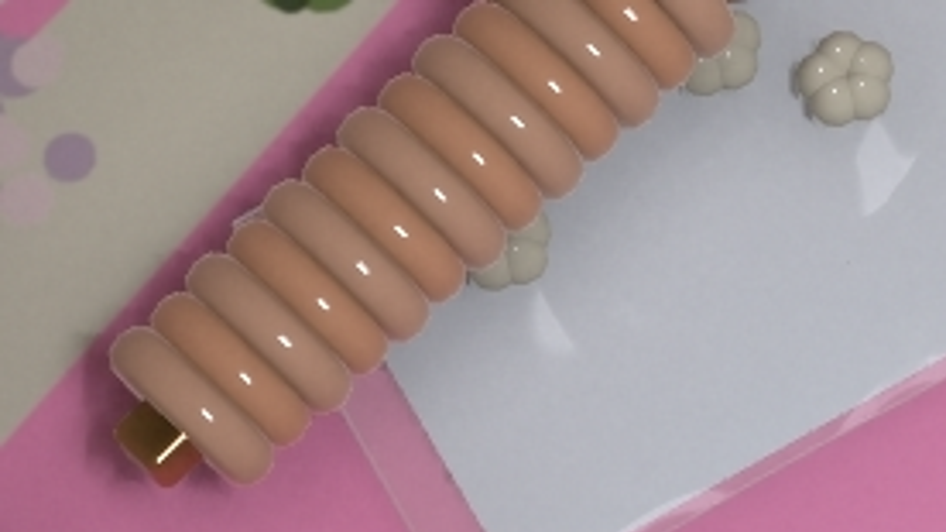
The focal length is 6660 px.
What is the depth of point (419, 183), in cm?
55.3
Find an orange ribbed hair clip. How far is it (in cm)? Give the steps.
Location: (491, 163)
Edge pixels: (341, 127), (474, 270)
Apparent size = √((474 − 341)² + (270 − 127)²) = 195 px
Physical size ≈ 1.6 cm
Distance from the camera = focal length × physical size / apparent size = 6660 × 1.6 / 195 = 54.6 cm
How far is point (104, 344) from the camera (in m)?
0.573
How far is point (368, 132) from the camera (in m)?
0.556
